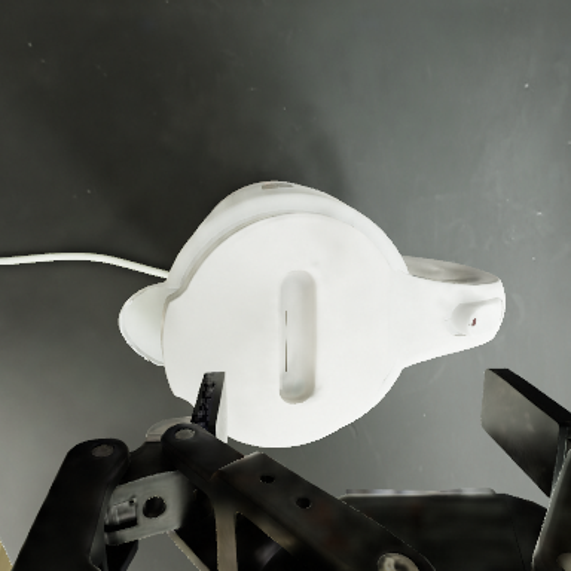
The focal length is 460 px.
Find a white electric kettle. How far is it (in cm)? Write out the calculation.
Location: (283, 313)
Edges: (209, 214), (390, 388)
Size in pixels = sqrt((390 - 209)^2 + (388 - 214)^2) = 251 px
Real size ≈ 11.9 cm
Distance = focal length * real size / size in pixels = 460 * 11.9 / 251 = 21.8 cm
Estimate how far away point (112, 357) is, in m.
0.417
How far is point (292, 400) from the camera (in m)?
0.206
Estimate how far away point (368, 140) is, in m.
0.362
